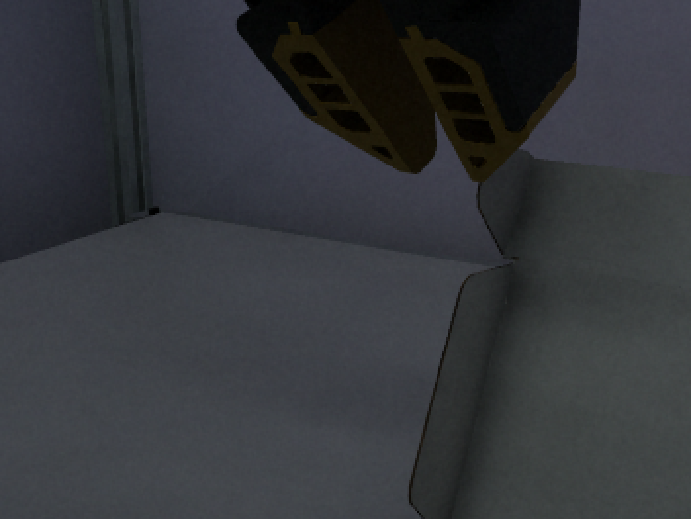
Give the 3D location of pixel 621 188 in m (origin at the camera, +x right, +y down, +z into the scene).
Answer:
(0.093, -0.024, 0.300)

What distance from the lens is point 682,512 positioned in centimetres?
26.2

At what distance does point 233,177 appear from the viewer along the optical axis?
2.879 ft

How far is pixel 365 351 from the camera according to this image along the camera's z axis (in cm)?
55.5

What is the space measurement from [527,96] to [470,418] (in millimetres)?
116

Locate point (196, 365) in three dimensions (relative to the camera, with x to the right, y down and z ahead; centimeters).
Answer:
(-8.4, 6.1, 54.0)

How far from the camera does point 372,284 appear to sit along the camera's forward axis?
0.67 m

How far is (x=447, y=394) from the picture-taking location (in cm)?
27.7

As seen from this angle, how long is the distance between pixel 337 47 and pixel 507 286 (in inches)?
4.22

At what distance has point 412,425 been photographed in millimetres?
463

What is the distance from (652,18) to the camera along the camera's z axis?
644 mm

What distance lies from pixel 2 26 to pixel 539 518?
67.4cm

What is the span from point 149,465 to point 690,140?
44.6 cm

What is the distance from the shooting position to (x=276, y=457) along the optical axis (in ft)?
1.43

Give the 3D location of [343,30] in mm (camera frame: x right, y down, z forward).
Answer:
(0, -60, 243)

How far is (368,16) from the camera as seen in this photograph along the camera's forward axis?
0.823 ft
